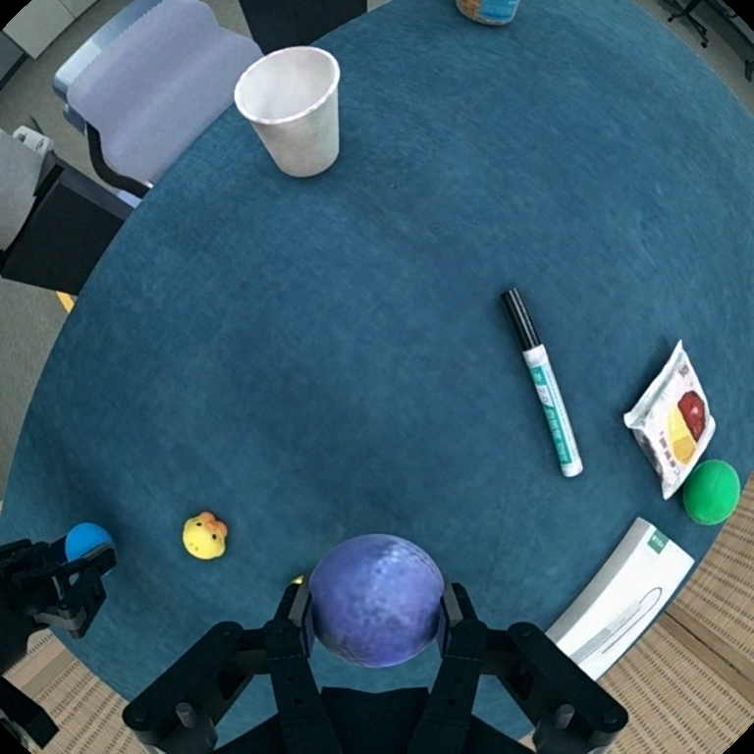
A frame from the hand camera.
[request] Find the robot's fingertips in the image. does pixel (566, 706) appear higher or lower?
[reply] lower
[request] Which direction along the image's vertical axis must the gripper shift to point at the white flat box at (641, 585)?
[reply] down
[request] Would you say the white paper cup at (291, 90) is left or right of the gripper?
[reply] left
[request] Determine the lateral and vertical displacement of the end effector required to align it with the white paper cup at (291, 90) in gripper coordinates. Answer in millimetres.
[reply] left by 63, up by 309
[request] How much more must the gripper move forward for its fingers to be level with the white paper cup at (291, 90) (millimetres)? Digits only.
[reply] 61
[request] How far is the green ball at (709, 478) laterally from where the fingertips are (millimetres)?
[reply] right by 295
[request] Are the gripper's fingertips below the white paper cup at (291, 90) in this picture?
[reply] yes
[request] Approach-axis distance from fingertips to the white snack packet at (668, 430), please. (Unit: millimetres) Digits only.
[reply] 75
